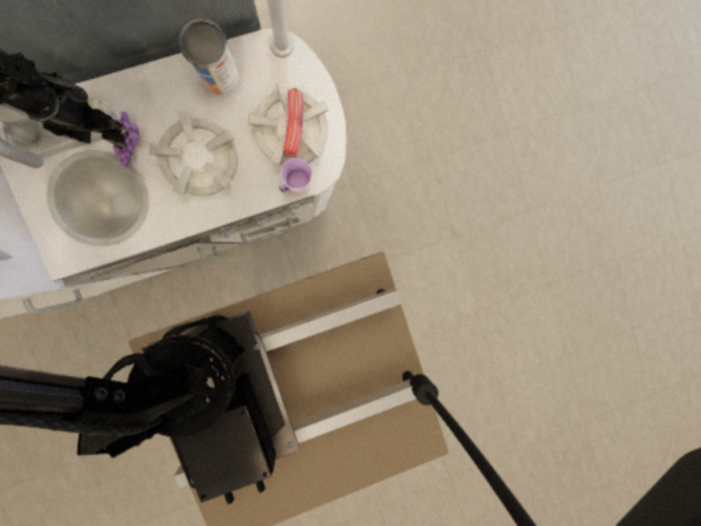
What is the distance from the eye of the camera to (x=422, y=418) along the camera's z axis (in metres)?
0.46

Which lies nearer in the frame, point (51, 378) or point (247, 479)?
point (51, 378)

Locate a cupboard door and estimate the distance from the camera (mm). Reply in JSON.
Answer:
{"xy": [200, 249], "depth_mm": 598}

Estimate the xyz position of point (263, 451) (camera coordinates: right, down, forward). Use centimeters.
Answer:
(-10.4, 22.4, 32.1)

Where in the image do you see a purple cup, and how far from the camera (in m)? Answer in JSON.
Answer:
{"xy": [296, 175], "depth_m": 0.493}

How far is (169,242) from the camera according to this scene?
0.47 meters

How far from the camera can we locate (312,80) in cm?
48.8

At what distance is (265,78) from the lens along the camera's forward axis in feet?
1.56

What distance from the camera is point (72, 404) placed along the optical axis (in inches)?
6.33

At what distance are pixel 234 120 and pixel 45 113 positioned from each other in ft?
0.80

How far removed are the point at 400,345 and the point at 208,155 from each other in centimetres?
45.0

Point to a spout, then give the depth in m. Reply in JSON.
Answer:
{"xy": [11, 151], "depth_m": 0.317}

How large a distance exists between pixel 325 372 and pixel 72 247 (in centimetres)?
48.0

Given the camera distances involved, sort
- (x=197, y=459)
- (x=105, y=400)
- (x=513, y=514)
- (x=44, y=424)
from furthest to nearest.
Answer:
(x=197, y=459)
(x=513, y=514)
(x=105, y=400)
(x=44, y=424)

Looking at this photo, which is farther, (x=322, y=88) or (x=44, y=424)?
(x=322, y=88)

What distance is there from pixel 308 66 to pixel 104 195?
1.473 feet

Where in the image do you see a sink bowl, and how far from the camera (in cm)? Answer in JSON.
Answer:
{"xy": [84, 215], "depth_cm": 47.6}

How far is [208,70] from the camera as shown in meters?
0.40

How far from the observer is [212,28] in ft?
1.28

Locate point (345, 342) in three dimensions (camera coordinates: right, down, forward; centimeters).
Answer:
(-1.0, 12.4, 42.8)

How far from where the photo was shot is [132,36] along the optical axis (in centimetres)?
44.9
